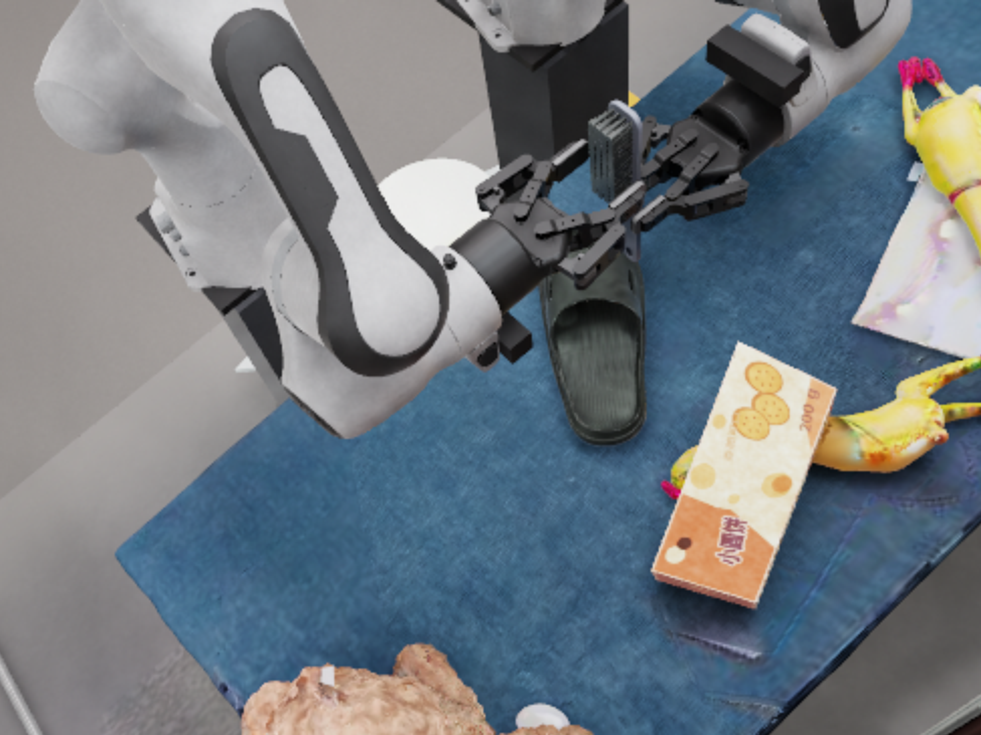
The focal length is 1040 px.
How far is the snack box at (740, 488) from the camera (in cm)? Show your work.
True span ≈ 22.6 cm
Endpoints: (701, 593), (788, 366)
Span in pixels = √((788 - 701)² + (593 - 366)²) = 243 px
Depth = focal length · true span / span in pixels = 1040 · 22.6 / 243 = 96.7 cm
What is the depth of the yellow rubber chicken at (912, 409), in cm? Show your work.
True span ≈ 6.8 cm
Endpoints: (900, 382), (930, 449)
Span in pixels = √((930 - 900)² + (449 - 382)²) = 73 px
Depth = focal length · true span / span in pixels = 1040 · 6.8 / 73 = 96.9 cm
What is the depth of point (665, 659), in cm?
99.2
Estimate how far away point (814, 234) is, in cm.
114.1
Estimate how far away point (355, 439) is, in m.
1.152
